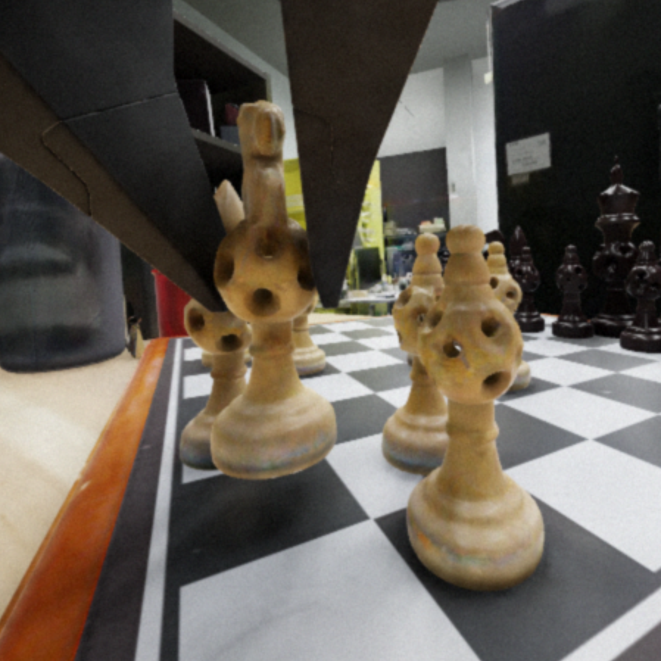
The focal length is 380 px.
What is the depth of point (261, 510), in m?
0.094
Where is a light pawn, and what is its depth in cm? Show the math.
Position in the image: (448, 524)
Edge pixels: (447, 263), (482, 590)
Size in pixels = √((482 − 447)² + (590 − 263)²) = 329 px
True size ≈ 6.0 cm
Depth = focal length × true size ÷ size in pixels = 380 × 6.0 ÷ 329 = 6.9 cm
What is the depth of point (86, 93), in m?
0.062
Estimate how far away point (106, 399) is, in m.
0.241
